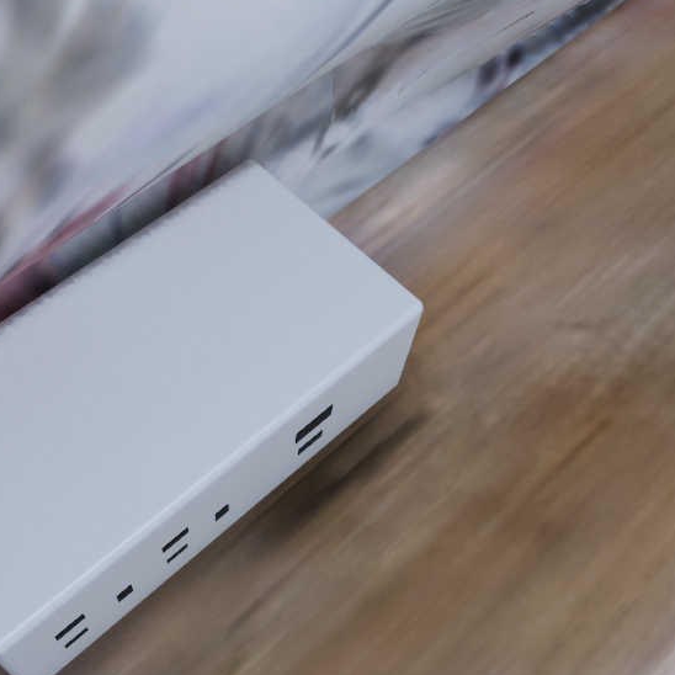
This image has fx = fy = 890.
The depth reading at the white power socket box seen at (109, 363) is 8.5 inches.
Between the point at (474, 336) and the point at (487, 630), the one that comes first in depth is the point at (487, 630).
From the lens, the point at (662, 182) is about 13.0 inches away.
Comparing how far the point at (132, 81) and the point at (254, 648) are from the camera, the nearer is the point at (132, 81).
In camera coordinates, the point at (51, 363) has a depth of 8.4 inches.
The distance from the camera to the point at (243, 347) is 8.7 inches.
